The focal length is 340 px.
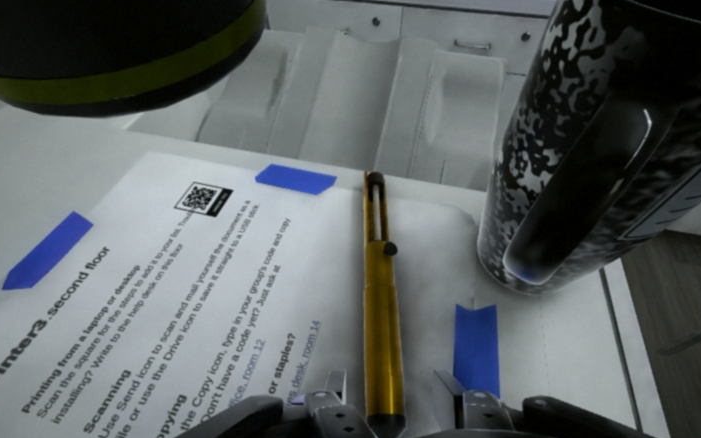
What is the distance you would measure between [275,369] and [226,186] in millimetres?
150

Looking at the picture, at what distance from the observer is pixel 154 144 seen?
30.3 centimetres

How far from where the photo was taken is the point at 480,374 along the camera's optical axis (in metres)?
0.178

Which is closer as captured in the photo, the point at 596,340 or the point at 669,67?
the point at 669,67

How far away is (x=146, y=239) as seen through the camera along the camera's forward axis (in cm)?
23.6

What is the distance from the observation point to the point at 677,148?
0.105 m

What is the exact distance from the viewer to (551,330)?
0.637 ft

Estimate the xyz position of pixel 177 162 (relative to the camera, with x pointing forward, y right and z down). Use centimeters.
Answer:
(28.7, -14.6, -4.8)

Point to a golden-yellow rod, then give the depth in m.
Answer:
(383, 425), 0.147 m

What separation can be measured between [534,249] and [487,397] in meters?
0.055

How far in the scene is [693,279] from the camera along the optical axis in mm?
1315

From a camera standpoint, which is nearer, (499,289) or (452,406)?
(452,406)

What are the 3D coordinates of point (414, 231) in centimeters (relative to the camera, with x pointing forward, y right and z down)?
(24.0, 4.6, 0.9)

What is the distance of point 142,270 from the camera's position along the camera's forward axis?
0.220 meters

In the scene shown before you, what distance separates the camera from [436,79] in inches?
15.82

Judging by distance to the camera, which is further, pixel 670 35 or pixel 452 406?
pixel 452 406

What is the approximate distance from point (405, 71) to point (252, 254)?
0.983ft

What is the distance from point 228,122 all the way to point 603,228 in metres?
0.395
